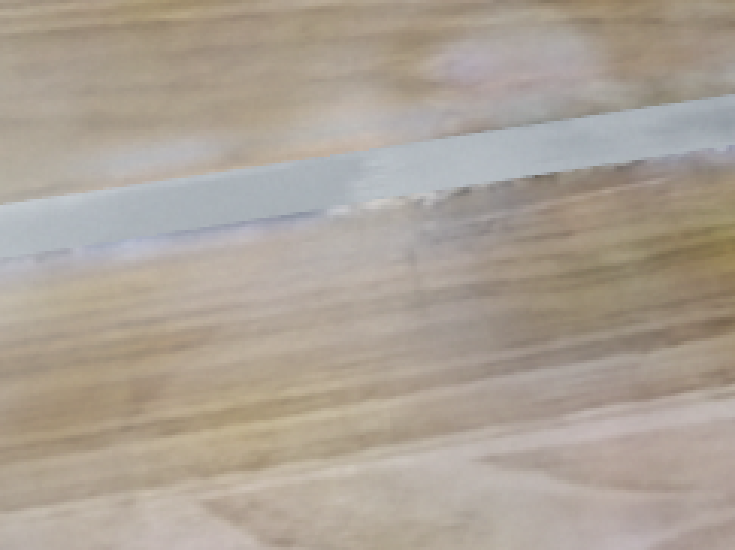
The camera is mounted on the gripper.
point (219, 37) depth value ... 45.6 centimetres
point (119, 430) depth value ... 38.0 centimetres
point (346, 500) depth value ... 36.4 centimetres
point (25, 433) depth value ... 38.1 centimetres
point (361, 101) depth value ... 43.7 centimetres
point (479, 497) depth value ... 36.2 centimetres
